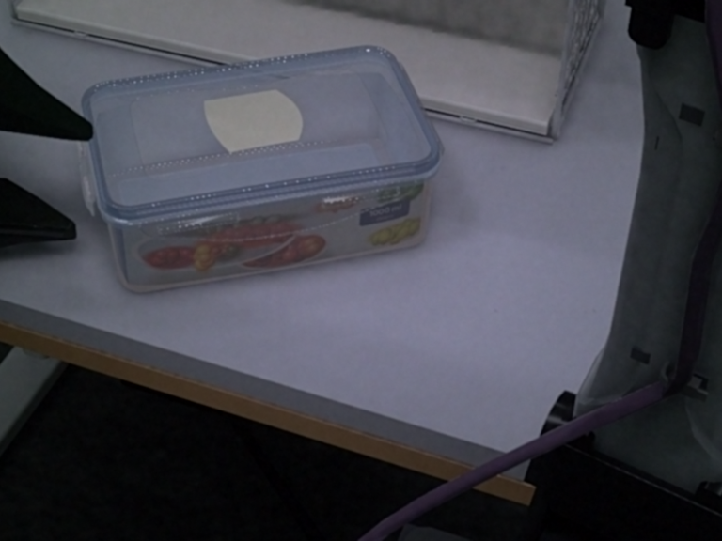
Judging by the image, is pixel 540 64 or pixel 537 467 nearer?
pixel 537 467

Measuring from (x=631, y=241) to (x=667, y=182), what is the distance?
32mm

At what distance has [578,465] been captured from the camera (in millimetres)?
482

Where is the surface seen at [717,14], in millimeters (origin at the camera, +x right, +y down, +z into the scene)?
(87, -62, 316)

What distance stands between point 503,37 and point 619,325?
0.510 metres

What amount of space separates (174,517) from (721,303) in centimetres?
104.8

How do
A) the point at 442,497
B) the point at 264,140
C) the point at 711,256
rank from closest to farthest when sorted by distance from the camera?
the point at 711,256 < the point at 442,497 < the point at 264,140

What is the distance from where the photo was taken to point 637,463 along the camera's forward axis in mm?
469

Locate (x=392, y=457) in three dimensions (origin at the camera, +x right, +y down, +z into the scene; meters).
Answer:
(0.017, 0.101, 0.699)

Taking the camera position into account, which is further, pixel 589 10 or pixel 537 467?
pixel 589 10

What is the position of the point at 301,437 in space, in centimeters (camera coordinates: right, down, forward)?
(-6.6, 18.5, 144.9)

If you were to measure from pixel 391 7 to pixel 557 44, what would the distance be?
122 mm

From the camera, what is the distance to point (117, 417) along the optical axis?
1.466m

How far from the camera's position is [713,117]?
13.85 inches

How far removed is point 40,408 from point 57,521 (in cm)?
16.1

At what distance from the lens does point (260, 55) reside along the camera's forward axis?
0.883 metres

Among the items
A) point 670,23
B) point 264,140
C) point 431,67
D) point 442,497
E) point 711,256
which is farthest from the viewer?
point 431,67

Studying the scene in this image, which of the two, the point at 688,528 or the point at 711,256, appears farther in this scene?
the point at 688,528

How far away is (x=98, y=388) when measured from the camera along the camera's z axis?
1.497 m

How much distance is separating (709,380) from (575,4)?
1.323 feet

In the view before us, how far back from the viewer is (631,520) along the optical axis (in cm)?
48.7

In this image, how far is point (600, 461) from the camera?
47.4 cm

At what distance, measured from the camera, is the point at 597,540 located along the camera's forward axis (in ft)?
1.725
